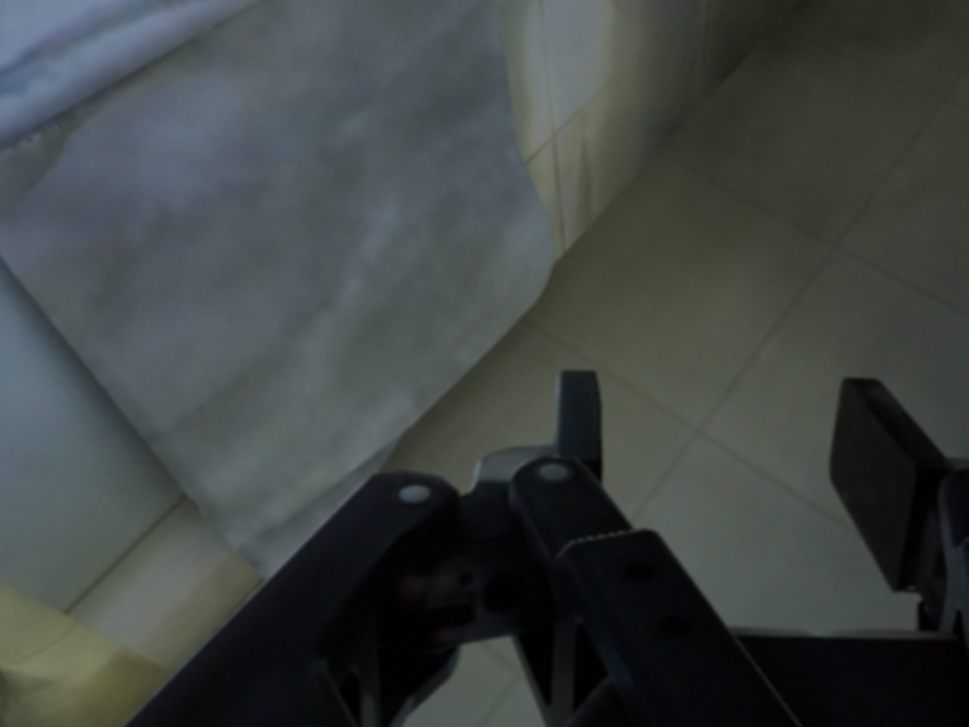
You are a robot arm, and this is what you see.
Before grasping point (33, 496), what lateral and vertical alignment move is needed?
left: 15.6 centimetres / down: 3.8 centimetres

How far ahead of your fingertips is the paper towel at (335, 299), counting only the way the gripper faces?
8.5 centimetres

sideways and vertical correction to aim the gripper at point (69, 554)?
left: 15.8 centimetres / down: 6.2 centimetres

How far is point (803, 377) displaced sideways from the gripper fingers?
right: 6.8 centimetres

teleop check: sideways distance from claw to the paper towel at (335, 299)?
left: 9.2 centimetres

please estimate depth for point (803, 377)
36.0 centimetres

